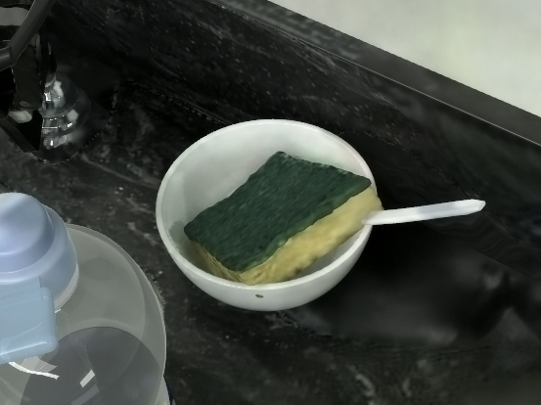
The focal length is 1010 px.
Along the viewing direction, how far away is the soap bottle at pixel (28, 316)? 241 millimetres
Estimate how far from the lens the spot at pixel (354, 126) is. 568 millimetres
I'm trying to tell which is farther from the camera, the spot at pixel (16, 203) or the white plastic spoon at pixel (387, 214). the white plastic spoon at pixel (387, 214)
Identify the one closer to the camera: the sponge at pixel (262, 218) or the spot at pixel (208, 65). the sponge at pixel (262, 218)
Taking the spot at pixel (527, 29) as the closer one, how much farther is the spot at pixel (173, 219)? 93 millimetres
